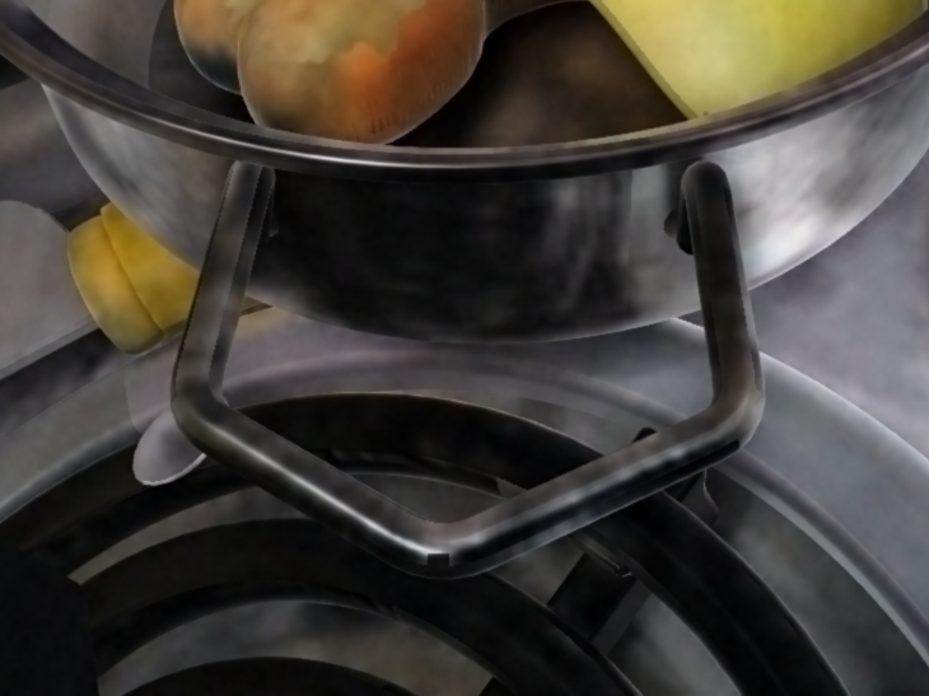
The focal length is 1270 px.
Prompt: gripper pushed 8 cm where it points... still short of pixel <706, 79>? (Y/N)
Response: N

Prompt: Robot: what's my move to pixel <784, 149> in my own frame, on all axes?
Response: 1.4 cm to the right, 3.0 cm up and 1.7 cm forward

Prompt: Looking down from my wrist, is pixel <271, 552> off to my left? (Y/N)
Response: Y

Prompt: Sideways and up-down adjustment to point the claw at pixel <706, 79>?
Response: 1.1 cm to the right and 3.2 cm up

Prompt: In the approach direction, what's the distance between the fingertips and pixel <271, 552>?
Response: around 2.1 cm

